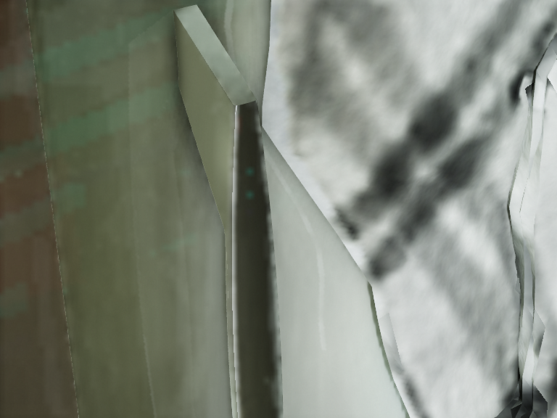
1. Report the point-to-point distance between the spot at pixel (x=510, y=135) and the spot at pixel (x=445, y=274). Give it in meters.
0.044
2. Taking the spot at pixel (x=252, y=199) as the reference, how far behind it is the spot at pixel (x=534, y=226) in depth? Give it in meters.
0.062
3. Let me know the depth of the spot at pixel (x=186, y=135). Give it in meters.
0.337
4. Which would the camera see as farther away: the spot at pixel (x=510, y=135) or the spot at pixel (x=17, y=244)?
spot at pixel (x=510, y=135)
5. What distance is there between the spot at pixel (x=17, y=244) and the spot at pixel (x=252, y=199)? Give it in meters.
0.057
